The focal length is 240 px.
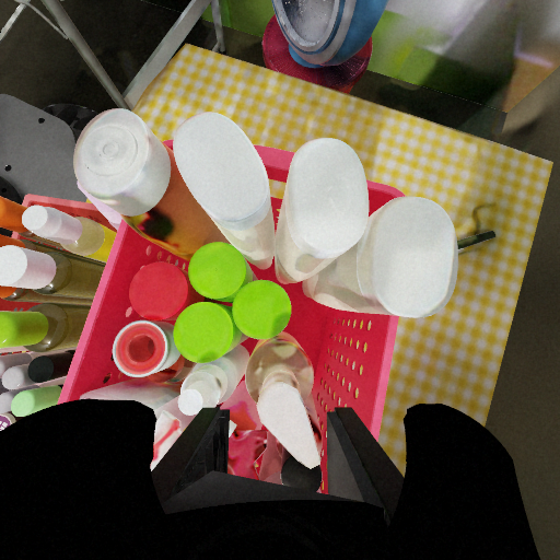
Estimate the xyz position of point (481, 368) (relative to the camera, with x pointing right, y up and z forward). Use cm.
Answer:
(23.3, -10.2, 28.2)

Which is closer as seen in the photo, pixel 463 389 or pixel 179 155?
pixel 179 155

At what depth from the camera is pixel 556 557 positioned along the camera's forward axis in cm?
31.9

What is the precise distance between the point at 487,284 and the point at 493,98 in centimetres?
87.6

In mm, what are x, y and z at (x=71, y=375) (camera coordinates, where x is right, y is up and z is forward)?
(-123, -56, 144)

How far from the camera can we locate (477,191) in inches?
12.31

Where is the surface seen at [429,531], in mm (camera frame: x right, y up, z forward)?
(7, -12, 12)

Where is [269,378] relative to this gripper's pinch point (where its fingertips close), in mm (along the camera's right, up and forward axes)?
(-6, -3, 70)

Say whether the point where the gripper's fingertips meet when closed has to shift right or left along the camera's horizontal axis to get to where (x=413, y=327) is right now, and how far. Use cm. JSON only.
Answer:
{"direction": "right", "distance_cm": 16.0}

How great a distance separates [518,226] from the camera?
306 mm

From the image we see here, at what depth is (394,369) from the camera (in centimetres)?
28.2

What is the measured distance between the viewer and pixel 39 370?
20.1 centimetres

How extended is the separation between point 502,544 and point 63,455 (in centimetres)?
2.3

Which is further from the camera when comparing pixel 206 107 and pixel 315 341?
pixel 206 107

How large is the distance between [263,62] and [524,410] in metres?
1.158

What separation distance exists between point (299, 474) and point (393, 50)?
107.7 cm

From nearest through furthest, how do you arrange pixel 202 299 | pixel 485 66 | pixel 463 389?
1. pixel 202 299
2. pixel 463 389
3. pixel 485 66

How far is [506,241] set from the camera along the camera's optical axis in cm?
30.3

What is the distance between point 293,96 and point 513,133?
0.813 metres

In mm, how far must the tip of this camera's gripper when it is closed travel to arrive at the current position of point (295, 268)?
97

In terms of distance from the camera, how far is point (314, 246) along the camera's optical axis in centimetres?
10.8

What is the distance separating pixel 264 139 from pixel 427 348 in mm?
332

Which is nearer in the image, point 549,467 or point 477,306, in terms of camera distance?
point 477,306

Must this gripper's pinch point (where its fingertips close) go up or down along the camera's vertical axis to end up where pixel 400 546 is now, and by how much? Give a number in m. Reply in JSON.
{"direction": "up", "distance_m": 0.047}

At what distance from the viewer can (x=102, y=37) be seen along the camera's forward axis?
85.1 cm

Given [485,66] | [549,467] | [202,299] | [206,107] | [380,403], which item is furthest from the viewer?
[485,66]

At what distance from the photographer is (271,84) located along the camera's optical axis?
1.102 ft
